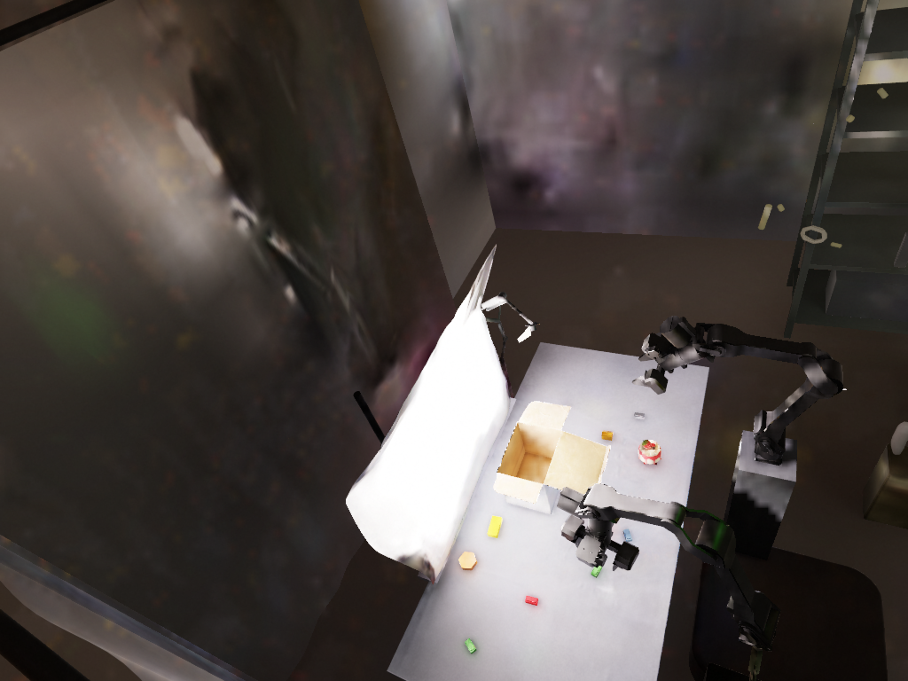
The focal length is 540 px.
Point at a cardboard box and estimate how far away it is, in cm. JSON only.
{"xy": [534, 473], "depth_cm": 168.2}
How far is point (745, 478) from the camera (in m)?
1.562
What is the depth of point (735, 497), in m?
1.648
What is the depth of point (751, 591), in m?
1.152
